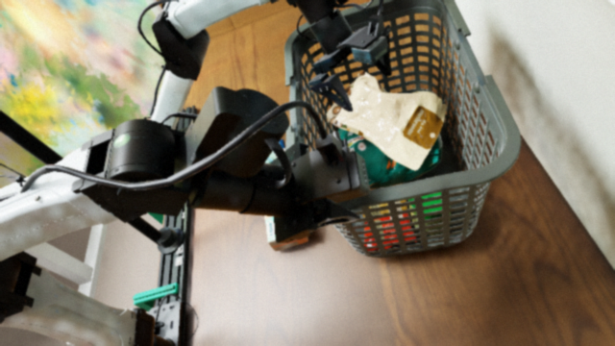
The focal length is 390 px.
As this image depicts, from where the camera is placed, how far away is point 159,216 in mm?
978

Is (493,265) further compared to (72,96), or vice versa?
(72,96)

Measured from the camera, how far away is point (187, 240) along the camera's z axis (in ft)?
2.910

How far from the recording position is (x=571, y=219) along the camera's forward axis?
66.9 centimetres

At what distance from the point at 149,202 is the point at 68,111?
1.532 meters

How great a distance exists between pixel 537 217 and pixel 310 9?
1.728ft

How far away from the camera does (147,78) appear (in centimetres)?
153.1

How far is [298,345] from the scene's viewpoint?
0.685 m

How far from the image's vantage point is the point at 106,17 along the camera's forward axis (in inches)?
52.32

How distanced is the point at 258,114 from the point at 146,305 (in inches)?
25.67

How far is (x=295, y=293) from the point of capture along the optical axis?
742 mm

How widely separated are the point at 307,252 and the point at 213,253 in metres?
0.216

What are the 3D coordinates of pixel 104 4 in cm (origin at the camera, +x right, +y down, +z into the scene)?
(-66.9, -55.5, 129.4)

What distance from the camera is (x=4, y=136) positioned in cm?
165.4

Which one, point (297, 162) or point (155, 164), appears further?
point (297, 162)

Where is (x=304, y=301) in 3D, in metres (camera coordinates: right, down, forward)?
(-0.006, 0.238, 0.728)

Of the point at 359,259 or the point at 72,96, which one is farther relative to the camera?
the point at 72,96

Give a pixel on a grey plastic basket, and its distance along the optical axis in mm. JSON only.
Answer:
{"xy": [455, 186], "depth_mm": 461}
